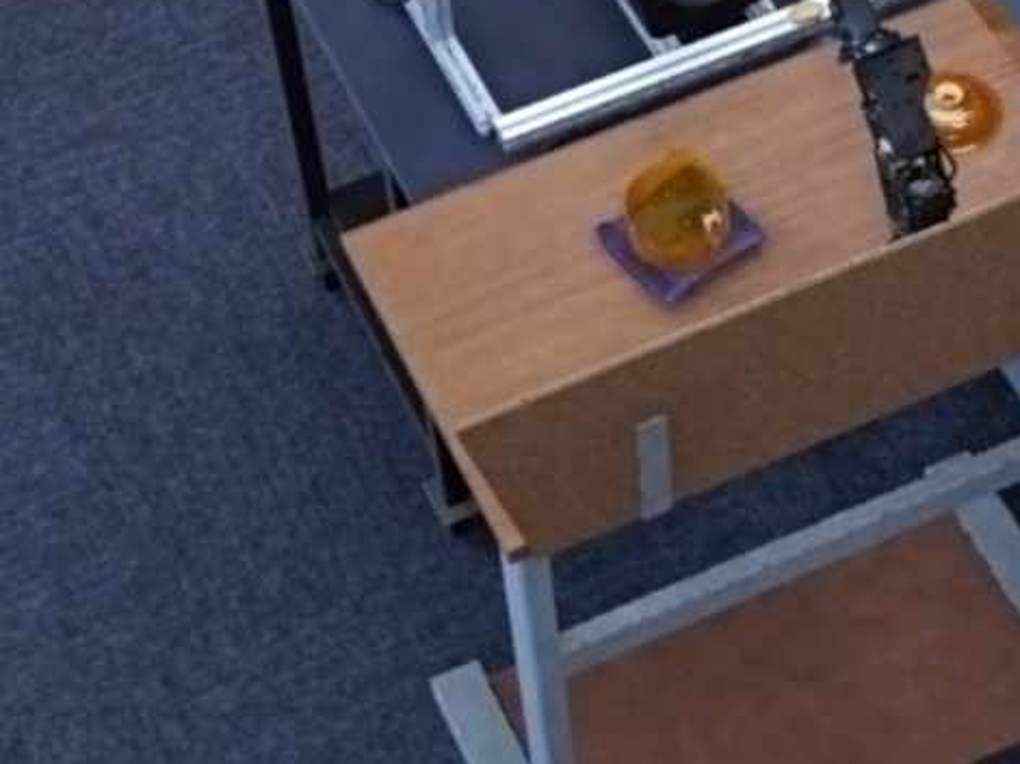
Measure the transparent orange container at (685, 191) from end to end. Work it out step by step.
Actual size ~ 9.0 cm
Endpoints: (635, 253), (718, 177)
Size in pixels = sqrt((718 - 635)**2 + (253 - 177)**2) = 113 px
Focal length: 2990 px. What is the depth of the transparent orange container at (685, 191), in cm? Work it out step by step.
Distance from the camera = focal length * actual size / size in pixels = 2990 * 9.0 / 113 = 238.1 cm
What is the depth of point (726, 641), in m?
2.949
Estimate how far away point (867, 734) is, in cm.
287.3
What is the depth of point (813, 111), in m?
2.483
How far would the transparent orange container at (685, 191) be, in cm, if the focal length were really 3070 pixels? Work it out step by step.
Distance from the camera = focal length * actual size / size in pixels = 3070 * 9.0 / 113 = 244.5 cm
